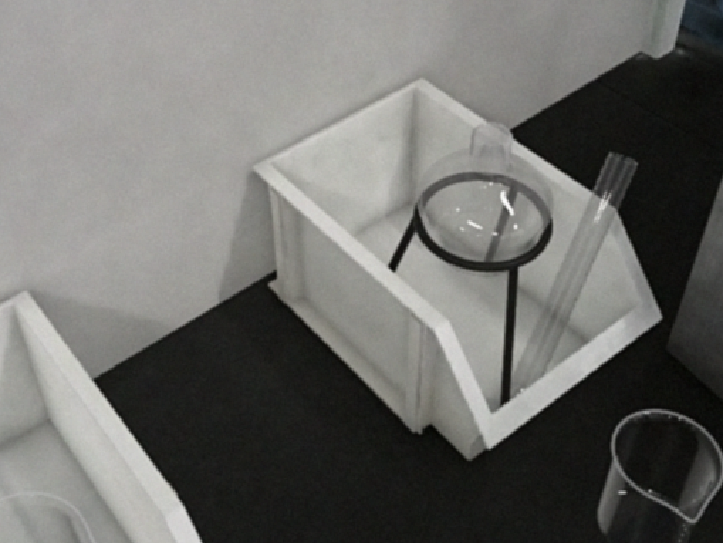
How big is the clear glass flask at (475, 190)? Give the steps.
Physical size ≈ 7.1 cm
Opposite edges: (446, 156), (528, 251)
Size in the image = √((528 - 446)² + (251 - 156)²) = 125 px
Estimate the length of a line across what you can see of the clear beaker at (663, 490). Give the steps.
Physical size ≈ 5.0 cm
Opposite edges: (610, 464), (702, 510)
Size in the image = √((702 - 610)² + (510 - 464)²) = 103 px
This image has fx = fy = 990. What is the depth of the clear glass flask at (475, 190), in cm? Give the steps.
Depth = focal length × physical size / size in the image = 990 × 7.1 / 125 = 56.2 cm
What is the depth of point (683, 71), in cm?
88.1
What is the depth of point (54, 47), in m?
0.508
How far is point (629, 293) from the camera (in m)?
0.611
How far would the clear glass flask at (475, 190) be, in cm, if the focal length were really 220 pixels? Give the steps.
Depth = focal length × physical size / size in the image = 220 × 7.1 / 125 = 12.5 cm
